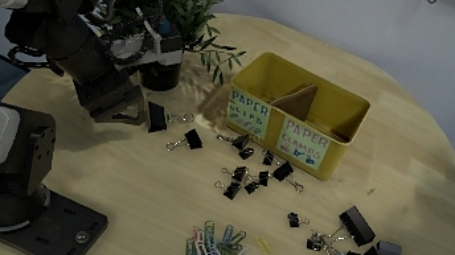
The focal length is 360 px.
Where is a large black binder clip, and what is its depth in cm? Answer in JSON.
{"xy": [154, 126], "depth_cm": 58.6}
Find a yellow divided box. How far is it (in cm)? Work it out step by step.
Location: (265, 77)
Opposite edges: (268, 151), (313, 73)
Size in pixels = sqrt((313 - 268)^2 + (151 - 73)^2) = 90 px
True size ≈ 15.6 cm
Distance = focal length * true size / size in pixels = 360 * 15.6 / 90 = 62.4 cm
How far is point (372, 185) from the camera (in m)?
0.605
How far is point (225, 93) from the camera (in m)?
0.691
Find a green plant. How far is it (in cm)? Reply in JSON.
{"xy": [197, 17], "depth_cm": 56.0}
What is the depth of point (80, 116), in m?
0.568
